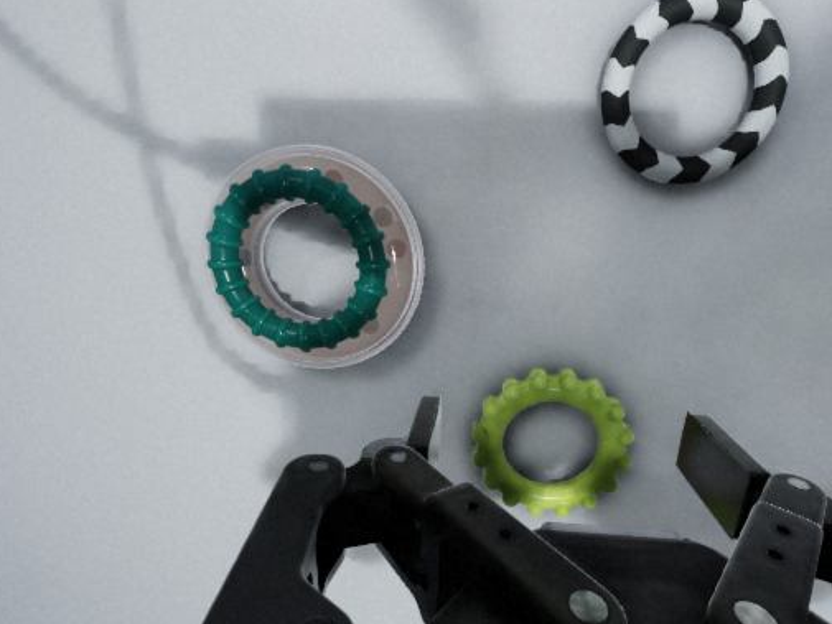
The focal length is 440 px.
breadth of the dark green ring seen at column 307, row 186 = 6.0cm
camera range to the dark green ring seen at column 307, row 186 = 13.8cm
